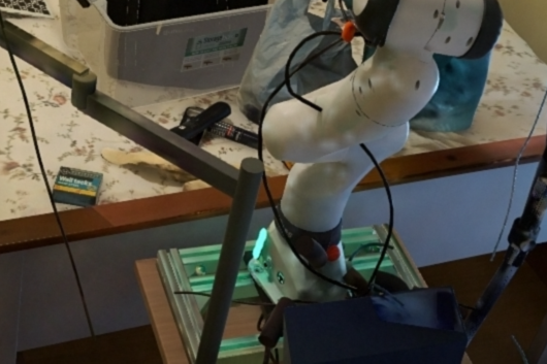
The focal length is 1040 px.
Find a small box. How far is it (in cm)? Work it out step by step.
Position in the image: (70, 183)
Opposite edges: (54, 183), (100, 191)
Apparent span = √((100 − 54)² + (191 − 183)²) = 47 px
Actual span ≈ 9.2 cm
Depth = focal length × actual span / apparent span = 1040 × 9.2 / 47 = 203.6 cm
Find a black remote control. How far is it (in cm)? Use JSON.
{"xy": [196, 124], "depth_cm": 231.1}
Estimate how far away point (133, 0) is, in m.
2.373
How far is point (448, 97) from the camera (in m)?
2.419
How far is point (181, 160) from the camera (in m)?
1.430
